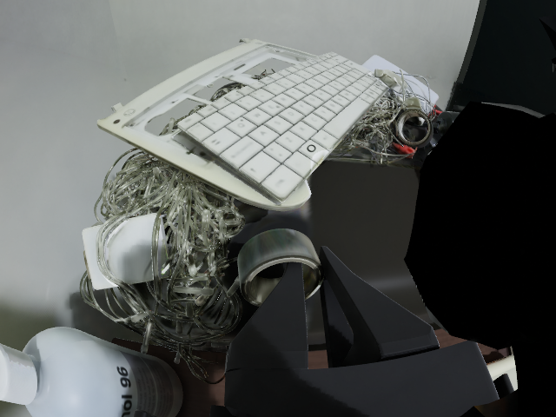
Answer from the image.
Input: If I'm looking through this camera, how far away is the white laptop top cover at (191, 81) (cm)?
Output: 22 cm.
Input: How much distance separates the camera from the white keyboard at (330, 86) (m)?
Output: 0.22 m.
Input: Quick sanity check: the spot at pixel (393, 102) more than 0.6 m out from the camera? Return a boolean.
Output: False
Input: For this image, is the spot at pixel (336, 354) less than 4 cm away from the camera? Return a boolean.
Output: False
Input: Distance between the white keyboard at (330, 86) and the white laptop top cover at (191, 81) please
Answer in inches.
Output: 5 in.
